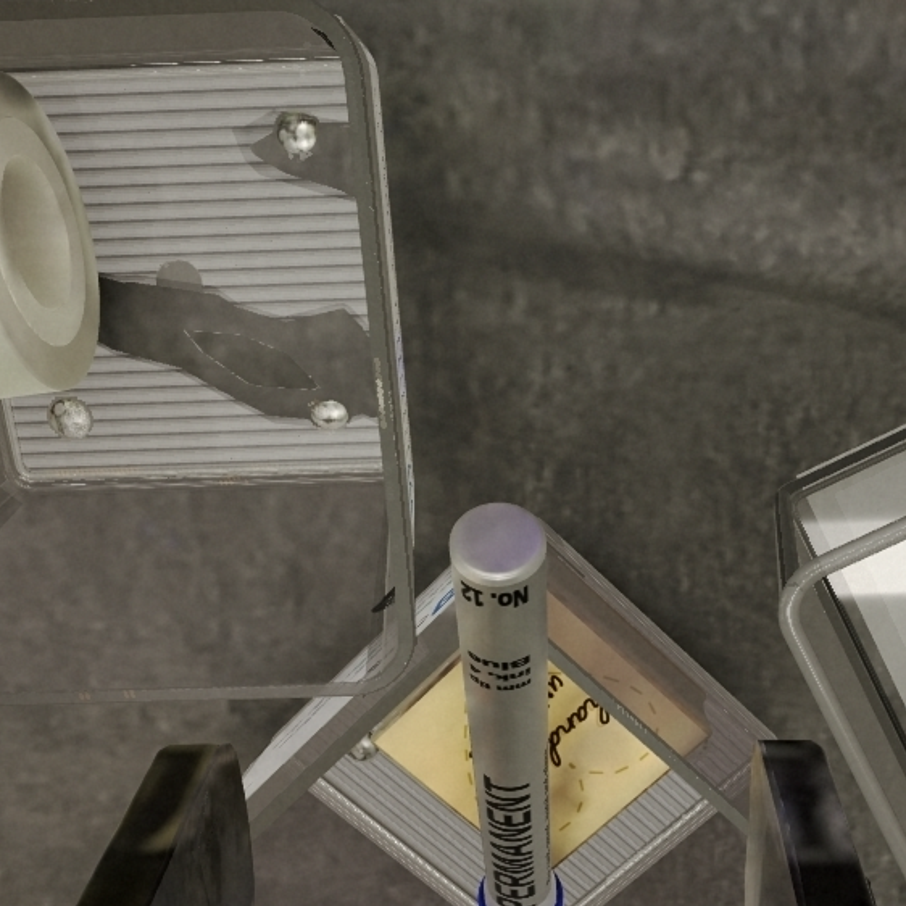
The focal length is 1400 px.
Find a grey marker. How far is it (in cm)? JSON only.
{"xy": [513, 724], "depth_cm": 21.0}
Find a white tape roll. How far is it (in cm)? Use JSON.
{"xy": [0, 316], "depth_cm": 21.8}
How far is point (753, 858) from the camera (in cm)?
13.9
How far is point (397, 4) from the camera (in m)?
0.248
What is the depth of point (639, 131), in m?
0.258
